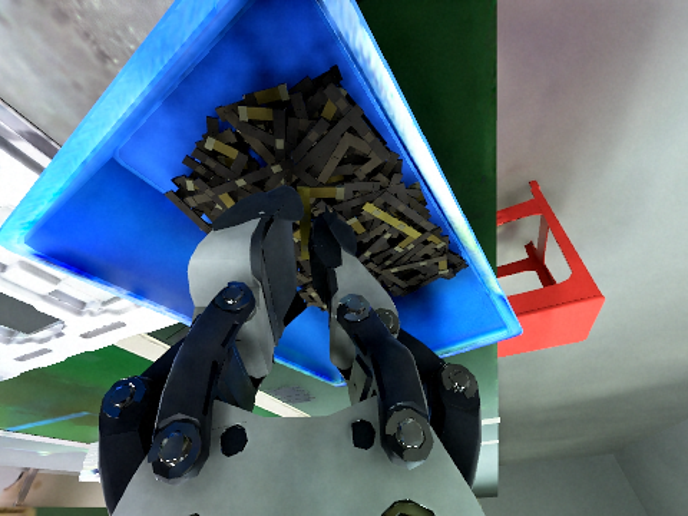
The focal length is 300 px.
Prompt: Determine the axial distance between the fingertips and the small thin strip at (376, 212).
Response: Approx. 0.8 inches.

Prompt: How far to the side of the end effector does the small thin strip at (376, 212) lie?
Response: Right: 1.4 inches.

